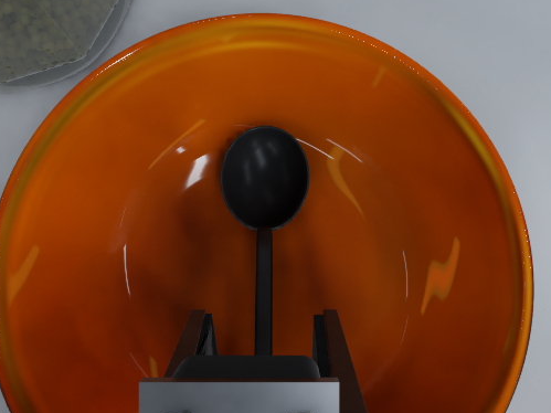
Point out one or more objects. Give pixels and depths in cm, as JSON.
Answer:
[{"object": "black scoop", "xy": [250, 189], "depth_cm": 23.2}]

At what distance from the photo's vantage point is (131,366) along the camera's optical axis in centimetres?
21.3

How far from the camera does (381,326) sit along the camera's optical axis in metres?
0.223

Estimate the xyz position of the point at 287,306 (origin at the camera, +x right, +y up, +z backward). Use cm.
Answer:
(0.6, -4.7, -22.9)

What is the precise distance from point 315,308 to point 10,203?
0.135 metres

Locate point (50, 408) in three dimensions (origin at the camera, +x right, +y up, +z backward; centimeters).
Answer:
(-8.2, -7.4, -18.1)

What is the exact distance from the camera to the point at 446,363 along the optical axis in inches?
7.74

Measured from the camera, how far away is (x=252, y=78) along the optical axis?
0.707 feet

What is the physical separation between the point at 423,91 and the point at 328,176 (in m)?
0.063

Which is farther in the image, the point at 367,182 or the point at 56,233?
the point at 367,182

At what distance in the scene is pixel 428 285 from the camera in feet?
0.705

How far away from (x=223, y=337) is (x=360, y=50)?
0.462 feet

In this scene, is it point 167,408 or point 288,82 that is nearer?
point 167,408

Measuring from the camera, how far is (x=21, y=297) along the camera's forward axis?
0.614 ft

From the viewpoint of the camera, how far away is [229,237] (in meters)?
0.234

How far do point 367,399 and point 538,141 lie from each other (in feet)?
0.521

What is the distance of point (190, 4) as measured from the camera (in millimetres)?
264
